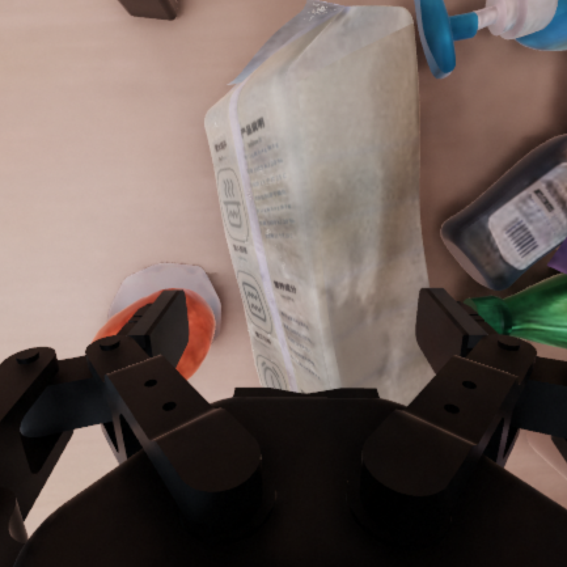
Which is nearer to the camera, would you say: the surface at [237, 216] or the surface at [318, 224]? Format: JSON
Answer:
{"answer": "surface at [318, 224]"}
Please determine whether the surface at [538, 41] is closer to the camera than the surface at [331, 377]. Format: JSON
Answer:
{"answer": false}
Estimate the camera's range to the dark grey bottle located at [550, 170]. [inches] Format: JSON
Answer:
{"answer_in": 10}
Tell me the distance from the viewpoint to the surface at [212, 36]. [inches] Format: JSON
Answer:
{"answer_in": 10}
